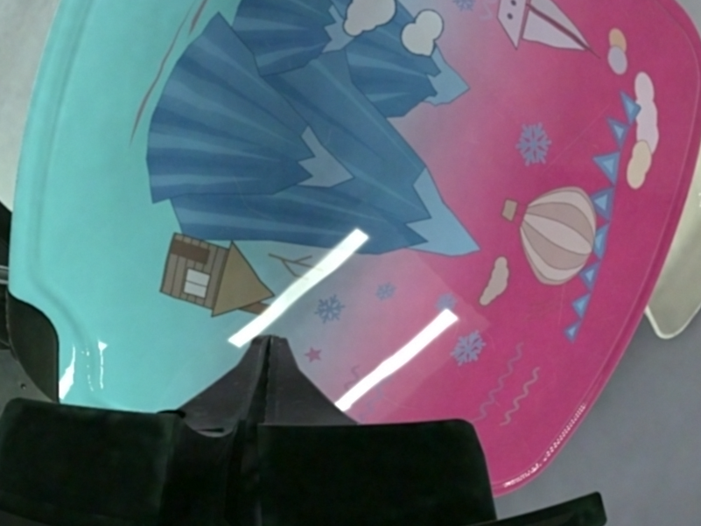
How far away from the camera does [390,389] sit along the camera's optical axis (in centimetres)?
20.2

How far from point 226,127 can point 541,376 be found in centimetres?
21.7

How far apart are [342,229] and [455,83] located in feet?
0.267

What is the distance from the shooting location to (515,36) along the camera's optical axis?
155mm

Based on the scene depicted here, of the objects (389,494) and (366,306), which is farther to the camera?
(366,306)

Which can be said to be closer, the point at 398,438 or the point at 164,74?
the point at 398,438

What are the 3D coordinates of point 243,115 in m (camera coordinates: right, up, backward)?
(-0.041, 0.059, -0.148)

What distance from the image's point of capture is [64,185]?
142mm

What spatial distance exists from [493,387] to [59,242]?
0.240 metres

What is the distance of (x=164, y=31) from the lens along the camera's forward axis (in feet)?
0.429

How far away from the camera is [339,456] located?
0.032 meters

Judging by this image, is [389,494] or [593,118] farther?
[593,118]

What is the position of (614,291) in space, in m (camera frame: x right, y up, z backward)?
(0.162, -0.016, -0.208)

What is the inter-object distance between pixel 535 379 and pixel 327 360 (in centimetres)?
12.8

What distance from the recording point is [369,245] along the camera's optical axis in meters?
0.174

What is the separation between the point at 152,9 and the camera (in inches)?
4.98

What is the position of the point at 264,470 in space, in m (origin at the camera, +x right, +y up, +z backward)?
(-0.007, -0.017, -0.030)

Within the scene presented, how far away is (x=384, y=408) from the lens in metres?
0.206

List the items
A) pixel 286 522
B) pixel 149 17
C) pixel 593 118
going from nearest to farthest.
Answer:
pixel 286 522
pixel 149 17
pixel 593 118

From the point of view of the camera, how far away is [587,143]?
0.578 feet

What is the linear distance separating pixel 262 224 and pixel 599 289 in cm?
19.2

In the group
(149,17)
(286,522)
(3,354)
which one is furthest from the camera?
(3,354)

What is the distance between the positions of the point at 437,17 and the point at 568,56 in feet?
0.238
